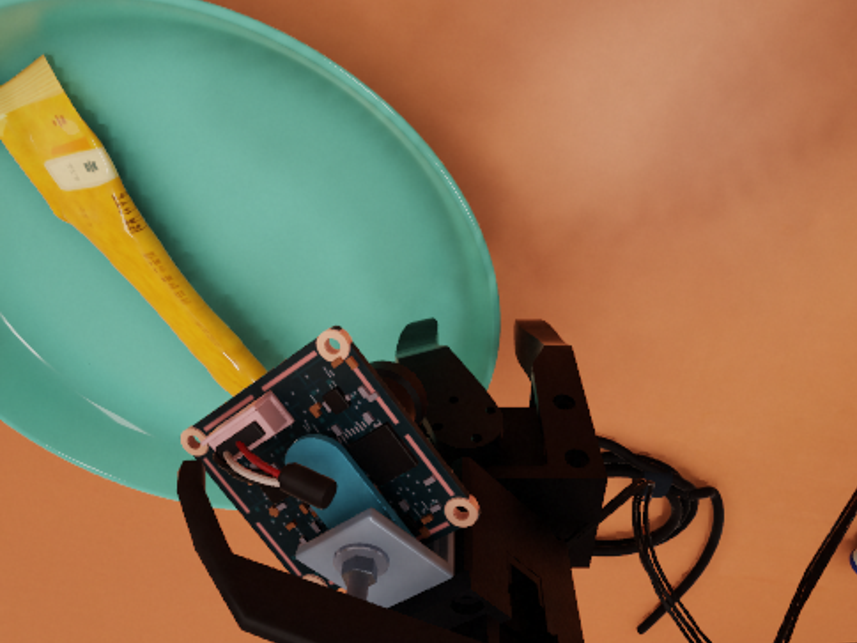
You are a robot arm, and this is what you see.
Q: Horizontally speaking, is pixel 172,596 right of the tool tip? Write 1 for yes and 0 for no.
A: 0
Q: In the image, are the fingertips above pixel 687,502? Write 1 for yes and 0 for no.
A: 1
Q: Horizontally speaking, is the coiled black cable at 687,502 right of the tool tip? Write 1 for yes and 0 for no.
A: 1
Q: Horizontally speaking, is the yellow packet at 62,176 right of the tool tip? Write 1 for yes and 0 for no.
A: 0
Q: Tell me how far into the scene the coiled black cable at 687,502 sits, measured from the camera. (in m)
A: approximately 0.278 m
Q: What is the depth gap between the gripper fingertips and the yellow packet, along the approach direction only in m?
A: approximately 0.008 m
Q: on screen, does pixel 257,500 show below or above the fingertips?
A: below
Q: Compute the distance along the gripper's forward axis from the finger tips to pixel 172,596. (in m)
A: approximately 0.057 m
